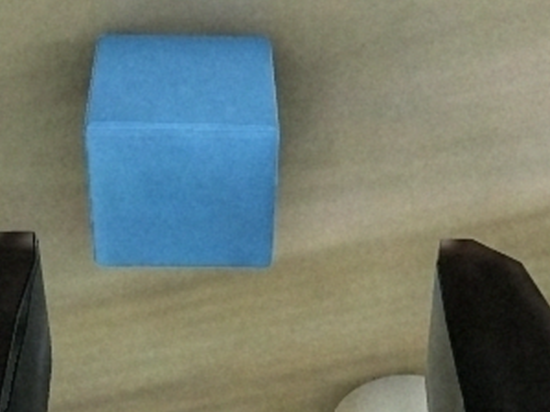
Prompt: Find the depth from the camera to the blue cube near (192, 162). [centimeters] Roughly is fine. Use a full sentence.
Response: From where the picture was taken, the blue cube near (192, 162) is about 18cm away.

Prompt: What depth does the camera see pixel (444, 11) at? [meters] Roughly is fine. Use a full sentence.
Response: Pixel (444, 11) sits 0.19m from the camera.

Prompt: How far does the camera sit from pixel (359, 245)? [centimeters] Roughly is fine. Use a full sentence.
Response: The range from the camera to pixel (359, 245) is 23cm.

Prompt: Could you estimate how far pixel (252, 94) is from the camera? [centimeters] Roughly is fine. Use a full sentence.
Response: The estimated depth of pixel (252, 94) from the camera is 18cm.

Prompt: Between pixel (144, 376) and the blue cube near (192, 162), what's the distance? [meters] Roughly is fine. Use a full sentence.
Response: Pixel (144, 376) and the blue cube near (192, 162) sit about 0.08m from each other.

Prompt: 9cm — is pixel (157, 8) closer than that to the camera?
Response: no

